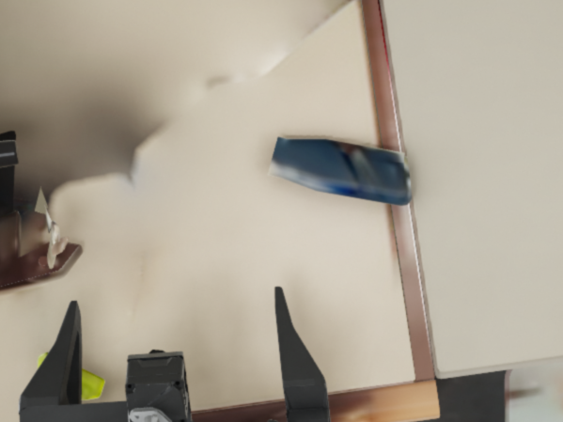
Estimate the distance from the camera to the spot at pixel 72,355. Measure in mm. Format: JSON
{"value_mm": 1127}
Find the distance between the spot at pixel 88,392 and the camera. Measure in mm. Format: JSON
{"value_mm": 1154}
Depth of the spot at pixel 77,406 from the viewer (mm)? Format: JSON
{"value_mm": 1066}
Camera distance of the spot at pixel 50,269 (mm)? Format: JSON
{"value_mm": 1163}
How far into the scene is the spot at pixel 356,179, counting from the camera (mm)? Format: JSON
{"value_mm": 1163}
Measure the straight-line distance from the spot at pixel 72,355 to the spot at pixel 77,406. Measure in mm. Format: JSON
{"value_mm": 65}
